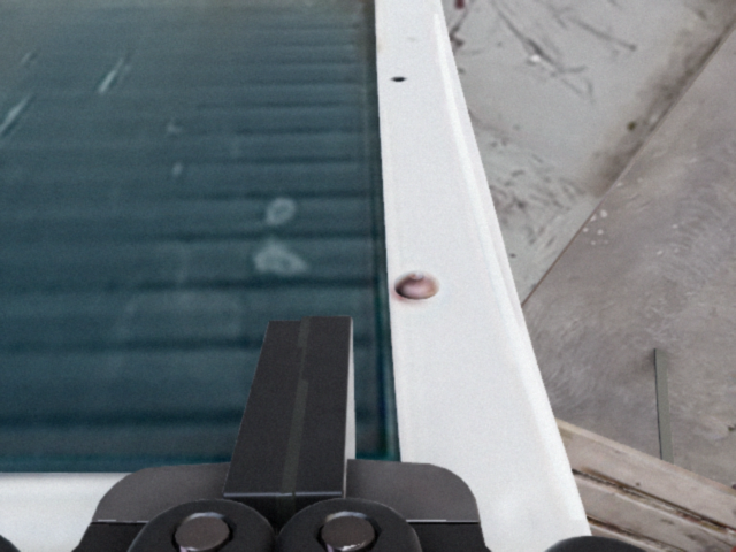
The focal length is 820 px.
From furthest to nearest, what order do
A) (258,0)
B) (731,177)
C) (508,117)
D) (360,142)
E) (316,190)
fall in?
1. (731,177)
2. (508,117)
3. (258,0)
4. (360,142)
5. (316,190)

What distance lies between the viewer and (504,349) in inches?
5.46

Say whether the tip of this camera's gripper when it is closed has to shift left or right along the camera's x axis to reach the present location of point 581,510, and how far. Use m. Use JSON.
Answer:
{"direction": "right", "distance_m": 0.036}

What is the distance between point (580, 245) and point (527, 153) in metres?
0.980

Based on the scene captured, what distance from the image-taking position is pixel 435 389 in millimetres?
130

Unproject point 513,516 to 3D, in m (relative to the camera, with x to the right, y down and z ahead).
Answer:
(0.019, 0.031, 0.108)

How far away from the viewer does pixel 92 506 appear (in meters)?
0.110

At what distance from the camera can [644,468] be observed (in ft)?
3.482

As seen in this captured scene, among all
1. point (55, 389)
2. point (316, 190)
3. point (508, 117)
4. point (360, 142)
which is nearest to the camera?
point (55, 389)

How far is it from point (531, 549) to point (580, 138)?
1.106ft

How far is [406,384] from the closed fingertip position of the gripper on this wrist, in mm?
23

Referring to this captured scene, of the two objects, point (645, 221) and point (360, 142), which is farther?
point (645, 221)

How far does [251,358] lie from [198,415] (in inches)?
0.63

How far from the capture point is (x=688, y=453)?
1582mm

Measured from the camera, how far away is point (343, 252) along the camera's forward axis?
0.568 feet

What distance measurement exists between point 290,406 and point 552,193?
361 mm

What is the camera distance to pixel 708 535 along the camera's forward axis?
1.121 m

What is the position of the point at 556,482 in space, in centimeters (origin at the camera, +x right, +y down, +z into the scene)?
(2.6, 2.8, 11.3)

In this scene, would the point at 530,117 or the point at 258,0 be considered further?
the point at 530,117

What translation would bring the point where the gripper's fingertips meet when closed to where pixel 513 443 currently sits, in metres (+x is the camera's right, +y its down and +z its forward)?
(0.029, 0.009, 0.006)

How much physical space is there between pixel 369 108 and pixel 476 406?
0.439ft

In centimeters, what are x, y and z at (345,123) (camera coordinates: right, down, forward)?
(-0.6, -4.3, 23.1)

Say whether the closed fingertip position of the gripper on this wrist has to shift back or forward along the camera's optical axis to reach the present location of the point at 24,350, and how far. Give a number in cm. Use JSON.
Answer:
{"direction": "forward", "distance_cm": 3.3}

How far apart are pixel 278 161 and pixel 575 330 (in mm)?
1298

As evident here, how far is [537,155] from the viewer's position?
0.417 metres

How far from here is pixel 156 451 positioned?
0.409 feet

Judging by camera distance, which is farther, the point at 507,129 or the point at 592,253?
the point at 592,253
